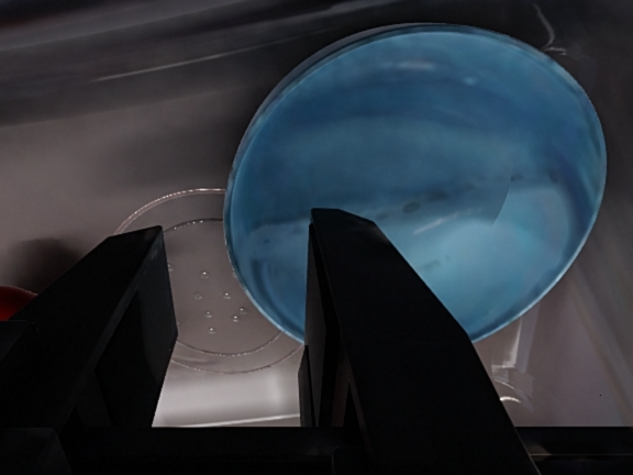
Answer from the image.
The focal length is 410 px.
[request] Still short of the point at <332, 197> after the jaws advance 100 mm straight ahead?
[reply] No.
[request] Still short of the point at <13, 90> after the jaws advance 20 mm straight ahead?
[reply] Yes.
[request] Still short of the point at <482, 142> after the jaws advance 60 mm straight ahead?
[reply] No.
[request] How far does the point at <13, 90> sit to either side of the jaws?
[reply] 57 mm to the left.
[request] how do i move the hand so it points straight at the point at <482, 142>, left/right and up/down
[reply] 59 mm to the right and 20 mm up.
